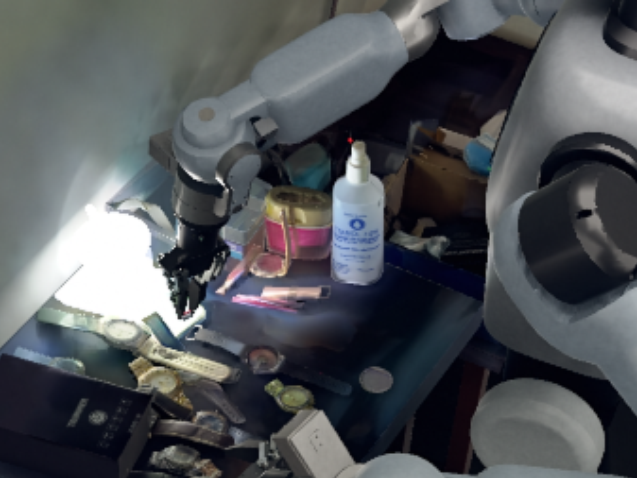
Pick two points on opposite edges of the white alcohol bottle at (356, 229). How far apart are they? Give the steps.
Real size ≈ 6.8 cm
Opposite edges: (333, 229), (383, 229)
Size in pixels = 383 − 333 = 50 px
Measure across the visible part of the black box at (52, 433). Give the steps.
Real size ≈ 12.7 cm
Opposite edges: (41, 473), (70, 372)
Size in pixels = √((70 − 41)² + (473 − 372)²) = 105 px
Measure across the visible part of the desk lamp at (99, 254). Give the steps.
Real size ≈ 8.0 cm
Opposite edges: (72, 245), (128, 264)
Size in pixels = √((128 − 72)² + (264 − 245)²) = 59 px
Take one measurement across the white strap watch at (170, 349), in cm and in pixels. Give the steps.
Real size ≈ 27.5 cm
Opposite edges: (50, 308), (240, 373)
Size in pixels = √((240 − 50)² + (373 − 308)²) = 201 px
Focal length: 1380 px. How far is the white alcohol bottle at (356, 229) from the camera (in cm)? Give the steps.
Distance from the camera = focal length × real size / size in pixels = 1380 × 6.8 / 50 = 187.7 cm
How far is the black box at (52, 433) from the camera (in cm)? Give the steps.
Distance from the camera = focal length × real size / size in pixels = 1380 × 12.7 / 105 = 166.9 cm
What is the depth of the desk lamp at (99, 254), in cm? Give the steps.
Distance from the camera = focal length × real size / size in pixels = 1380 × 8.0 / 59 = 187.1 cm
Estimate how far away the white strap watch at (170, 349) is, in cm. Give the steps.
Distance from the camera = focal length × real size / size in pixels = 1380 × 27.5 / 201 = 188.8 cm
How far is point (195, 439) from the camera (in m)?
1.71
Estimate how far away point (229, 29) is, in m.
2.06
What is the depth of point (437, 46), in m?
2.60
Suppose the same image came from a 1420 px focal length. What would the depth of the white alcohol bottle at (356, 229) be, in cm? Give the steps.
Distance from the camera = focal length × real size / size in pixels = 1420 × 6.8 / 50 = 193.1 cm
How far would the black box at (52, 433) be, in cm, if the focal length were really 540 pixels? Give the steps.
Distance from the camera = focal length × real size / size in pixels = 540 × 12.7 / 105 = 65.3 cm
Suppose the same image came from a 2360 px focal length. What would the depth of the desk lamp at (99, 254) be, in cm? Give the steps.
Distance from the camera = focal length × real size / size in pixels = 2360 × 8.0 / 59 = 320.0 cm
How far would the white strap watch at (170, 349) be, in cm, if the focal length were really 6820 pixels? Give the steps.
Distance from the camera = focal length × real size / size in pixels = 6820 × 27.5 / 201 = 933.1 cm
